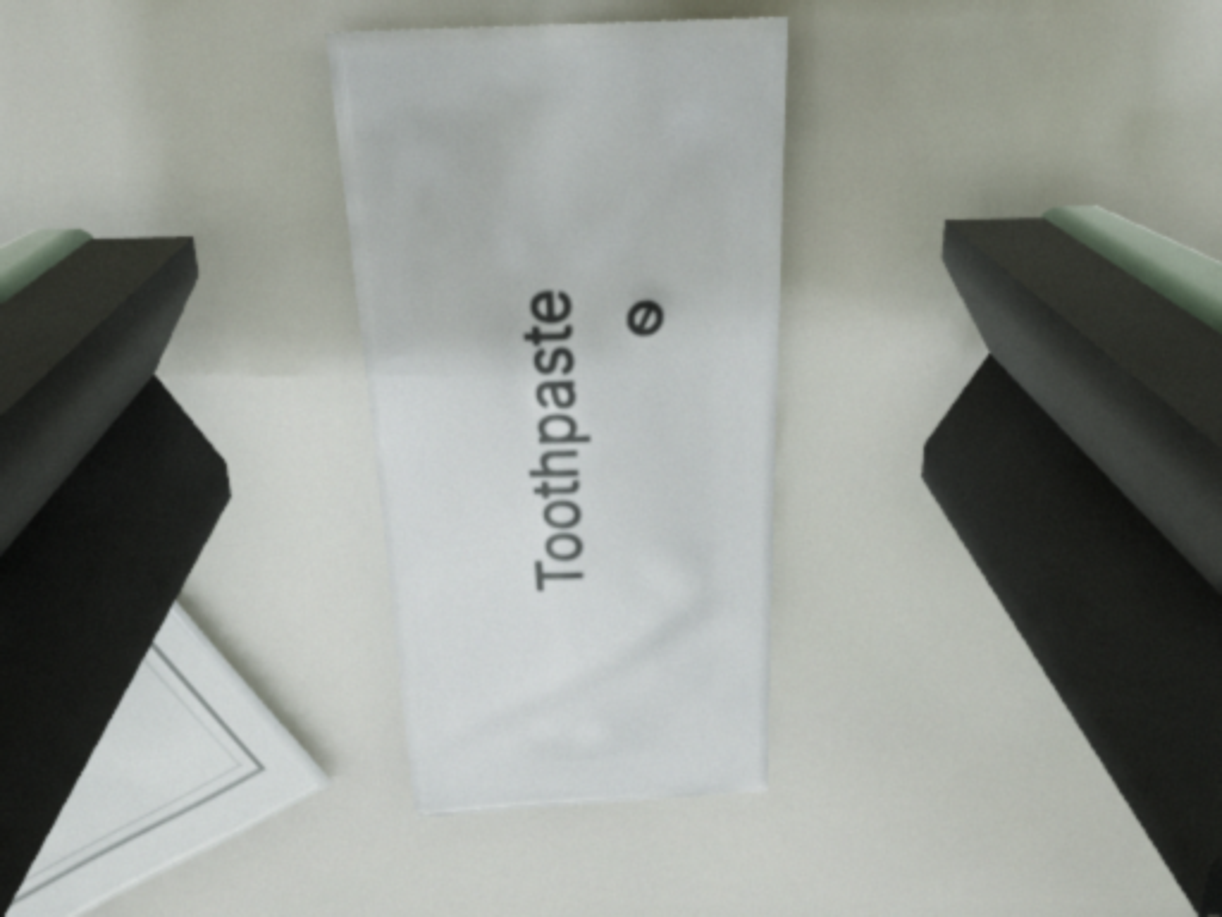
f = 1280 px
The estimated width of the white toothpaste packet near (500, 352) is 3.9 cm.
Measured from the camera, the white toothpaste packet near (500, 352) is 11.9 cm away.
